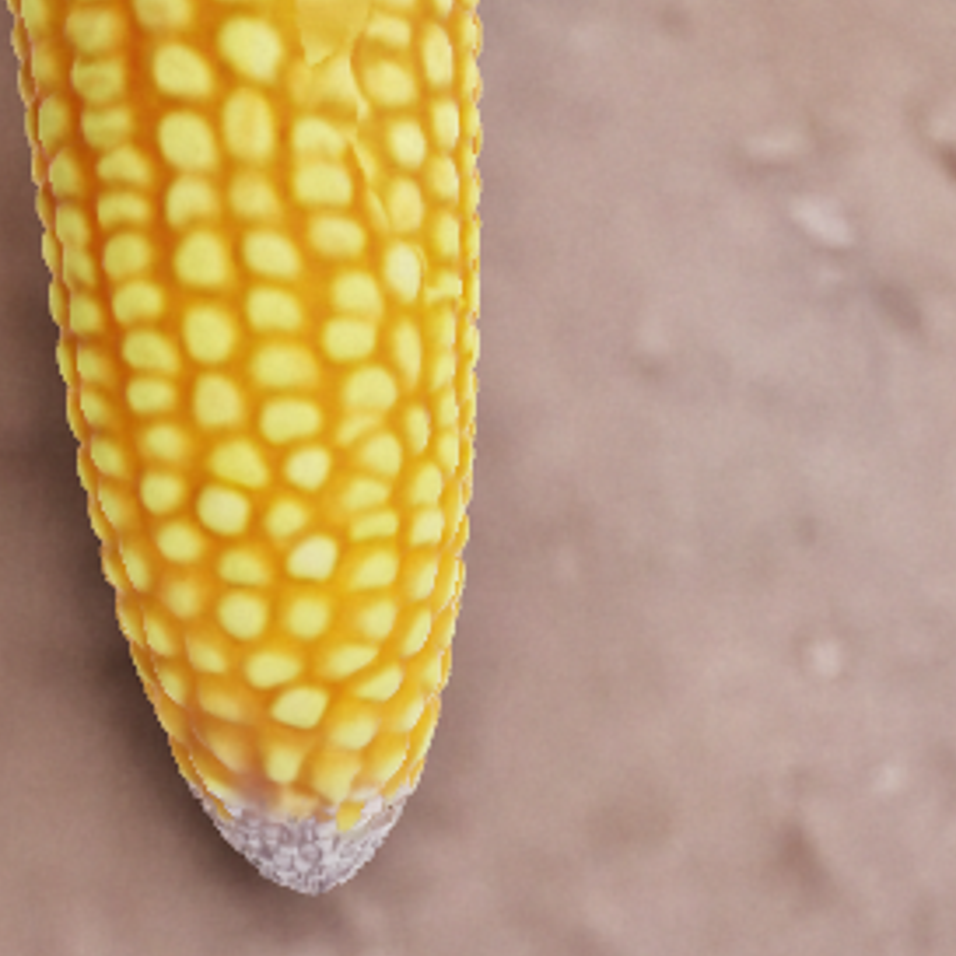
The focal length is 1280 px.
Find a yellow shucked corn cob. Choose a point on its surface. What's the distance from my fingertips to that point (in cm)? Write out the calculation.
Where the fingertips would meet: pixel (428, 911), depth: about 7.2 cm
Yellow shucked corn cob: pixel (271, 285), depth: about 12.9 cm
Ahead = object depth - fingertip depth = 12.9 - 7.2 = 5.7 cm
Right of the fingertips: about -1.8 cm
Down from the fingertips: about -5.0 cm
Straight-line distance = sqrt(ahead^2 + right^2 + down^2) = sqrt(5.7^2 + (-1.8)^2 + (-5.0)^2) = 7.8 cm
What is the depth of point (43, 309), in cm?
17.5
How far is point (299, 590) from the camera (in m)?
0.139
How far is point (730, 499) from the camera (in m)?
0.213
